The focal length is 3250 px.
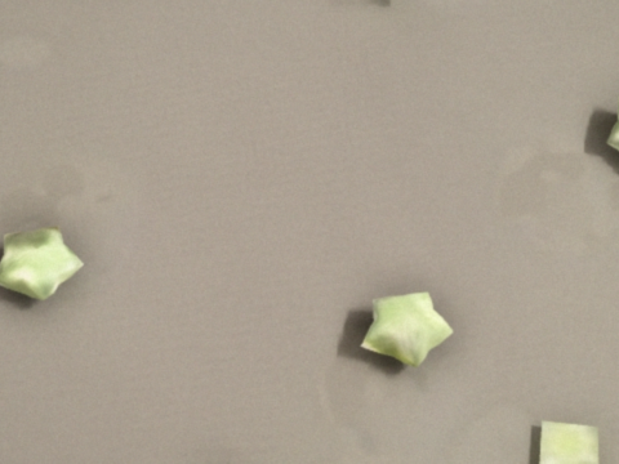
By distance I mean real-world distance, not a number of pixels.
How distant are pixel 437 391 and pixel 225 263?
4.8cm

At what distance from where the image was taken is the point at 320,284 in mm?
604

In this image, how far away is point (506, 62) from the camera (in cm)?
63.2

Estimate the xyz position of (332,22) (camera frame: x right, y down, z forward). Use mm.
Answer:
(4, -41, 636)

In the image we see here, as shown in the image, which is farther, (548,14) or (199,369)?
(548,14)

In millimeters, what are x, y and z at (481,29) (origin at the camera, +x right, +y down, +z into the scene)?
(34, -40, 636)

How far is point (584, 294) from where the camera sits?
603mm

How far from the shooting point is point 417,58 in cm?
63.2

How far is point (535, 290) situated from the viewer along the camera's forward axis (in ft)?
1.98

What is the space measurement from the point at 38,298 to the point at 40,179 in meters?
0.03

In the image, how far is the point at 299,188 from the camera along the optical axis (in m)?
0.61

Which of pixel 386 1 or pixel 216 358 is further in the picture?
pixel 386 1

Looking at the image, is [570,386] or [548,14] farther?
[548,14]

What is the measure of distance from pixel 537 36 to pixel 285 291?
0.252 feet

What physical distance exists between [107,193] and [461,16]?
80 millimetres

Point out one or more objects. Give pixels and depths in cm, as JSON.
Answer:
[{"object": "paper star", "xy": [423, 326], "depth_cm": 58.9}]

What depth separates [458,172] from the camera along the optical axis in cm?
61.8

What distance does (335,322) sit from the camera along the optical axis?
1.965 feet
